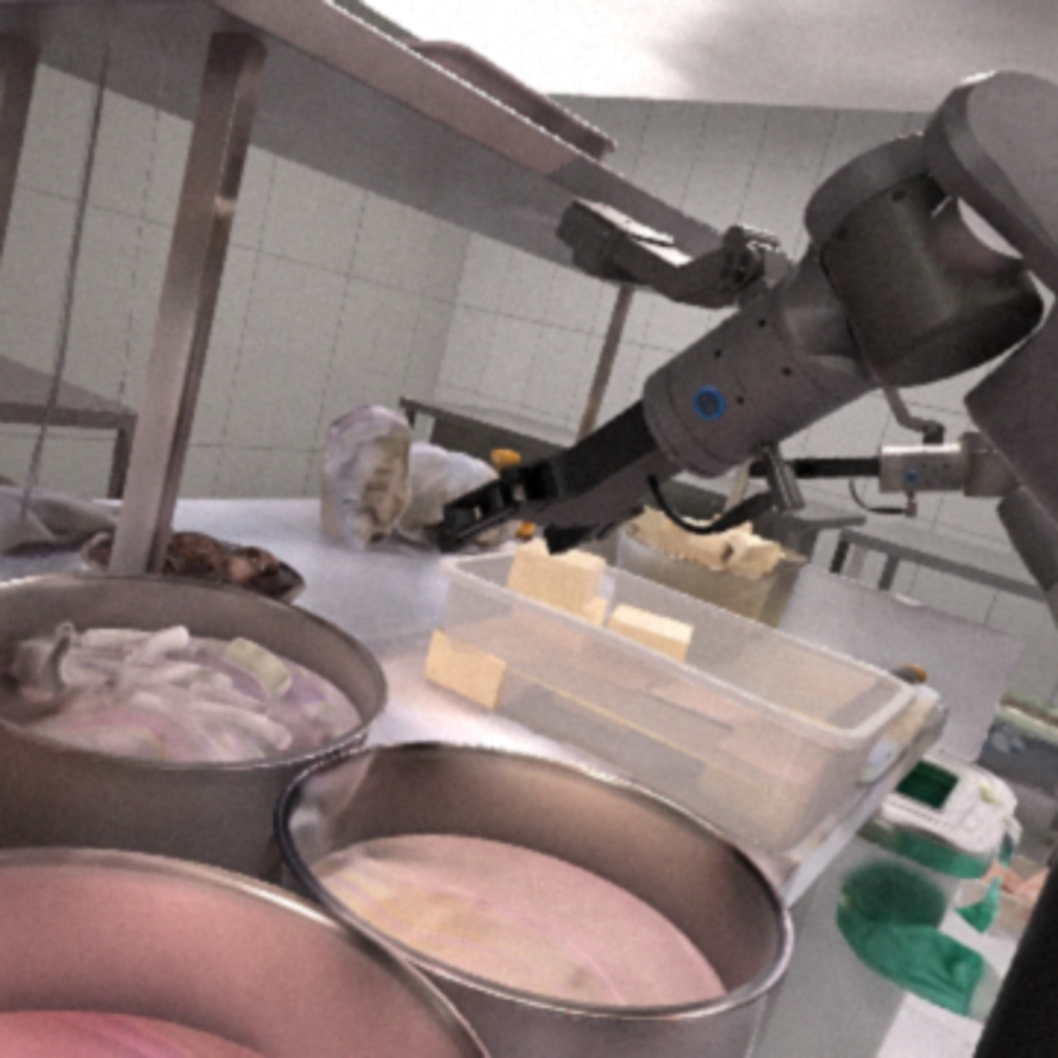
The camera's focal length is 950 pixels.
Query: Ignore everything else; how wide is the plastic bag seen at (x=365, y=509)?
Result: 12.2 centimetres
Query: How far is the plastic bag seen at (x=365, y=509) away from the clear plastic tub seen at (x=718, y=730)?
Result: 66.4 centimetres
